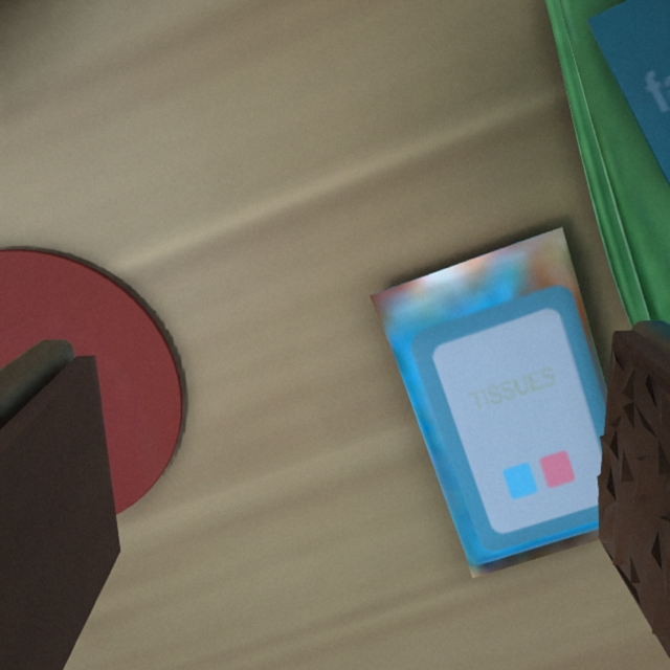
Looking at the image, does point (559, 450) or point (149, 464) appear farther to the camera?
point (149, 464)

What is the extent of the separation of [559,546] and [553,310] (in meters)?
0.080

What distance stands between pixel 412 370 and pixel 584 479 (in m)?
0.060

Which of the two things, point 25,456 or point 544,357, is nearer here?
point 25,456

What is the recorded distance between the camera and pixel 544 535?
22.9 cm

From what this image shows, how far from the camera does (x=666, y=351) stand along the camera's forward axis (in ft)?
0.247

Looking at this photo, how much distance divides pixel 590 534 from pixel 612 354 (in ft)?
0.575

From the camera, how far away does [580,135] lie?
208 millimetres

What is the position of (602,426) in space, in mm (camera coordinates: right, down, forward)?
(75, 26, 219)

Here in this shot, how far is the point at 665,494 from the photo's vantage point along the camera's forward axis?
2.78 inches

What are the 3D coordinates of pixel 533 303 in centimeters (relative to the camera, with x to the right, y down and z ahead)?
(5.3, -0.9, 20.8)

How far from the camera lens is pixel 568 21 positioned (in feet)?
0.609

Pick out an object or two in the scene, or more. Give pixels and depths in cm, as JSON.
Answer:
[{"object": "small blue packet", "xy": [462, 360], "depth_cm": 21.3}]

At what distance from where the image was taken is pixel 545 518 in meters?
0.227

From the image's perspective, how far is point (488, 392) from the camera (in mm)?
216

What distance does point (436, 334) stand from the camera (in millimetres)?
212

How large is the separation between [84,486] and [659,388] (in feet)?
0.186

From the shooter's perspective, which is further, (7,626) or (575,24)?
(575,24)
